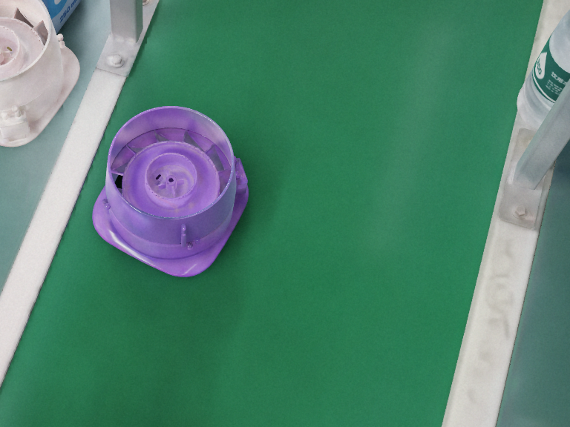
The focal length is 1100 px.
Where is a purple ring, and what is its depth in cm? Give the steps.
Position in the image: (140, 123)
Edges: (160, 243), (183, 107)
Span in the image = √((183 - 160)² + (243 - 107)²) = 138 px
Actual span ≈ 13.2 cm
Depth = focal length · actual span / span in the image = 1100 · 13.2 / 138 = 105.2 cm
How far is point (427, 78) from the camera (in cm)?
118.0
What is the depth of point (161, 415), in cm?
102.7
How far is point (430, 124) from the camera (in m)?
1.158
